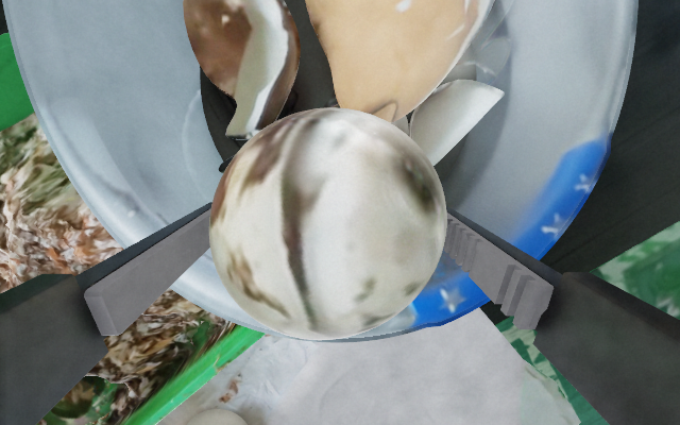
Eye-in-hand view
The range from the camera to the marbled cream ball at x=315, y=222 is 2.0 in.
Of the white curved shard at x=449, y=121 and the green tray at x=171, y=397, the one in front from the camera's view is the white curved shard.
Between the point at x=87, y=134 and the point at x=642, y=343, the one that lies farther from the camera is the point at x=87, y=134.
The straight-line distance between the marbled cream ball at x=315, y=222 and the green tray at x=171, y=397 is 13.3 in.
Comparing how far the point at x=666, y=143 and the point at x=49, y=182 are from the camera, the farther is the point at x=666, y=143.
Measured from the camera, the point at x=157, y=128 is 7.1 in away.
